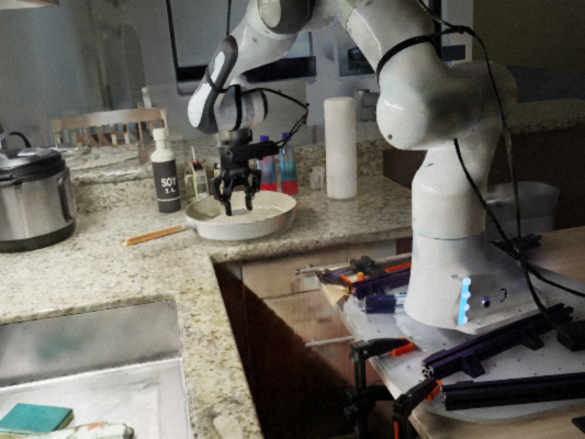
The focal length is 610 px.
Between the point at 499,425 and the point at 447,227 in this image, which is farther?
the point at 447,227

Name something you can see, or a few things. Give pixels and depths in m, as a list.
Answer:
- clamp [361, 267]: 1.278 m
- dark bottle [164, 190]: 1.723 m
- frying pan [204, 225]: 1.470 m

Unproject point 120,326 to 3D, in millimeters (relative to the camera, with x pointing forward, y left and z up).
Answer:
(1225, 348, -216)

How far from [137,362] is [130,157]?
2.481 feet

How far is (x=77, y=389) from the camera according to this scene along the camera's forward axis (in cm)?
119.4

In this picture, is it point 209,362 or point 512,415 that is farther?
point 209,362

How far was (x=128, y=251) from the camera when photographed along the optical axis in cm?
146.4

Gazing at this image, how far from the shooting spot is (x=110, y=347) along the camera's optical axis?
4.043 ft

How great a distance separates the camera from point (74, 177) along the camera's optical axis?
175.5cm

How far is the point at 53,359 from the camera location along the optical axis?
1.211 meters

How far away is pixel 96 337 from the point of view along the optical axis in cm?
121.9

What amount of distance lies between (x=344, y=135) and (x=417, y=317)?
0.830m

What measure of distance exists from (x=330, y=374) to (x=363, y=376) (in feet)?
2.305

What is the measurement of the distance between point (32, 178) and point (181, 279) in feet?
1.603

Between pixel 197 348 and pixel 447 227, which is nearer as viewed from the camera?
pixel 447 227

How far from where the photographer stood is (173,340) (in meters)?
1.260

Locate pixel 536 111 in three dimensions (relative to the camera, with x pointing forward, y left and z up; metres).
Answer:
(2.268, -0.892, 0.396)

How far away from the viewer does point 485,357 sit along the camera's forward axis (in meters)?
0.940
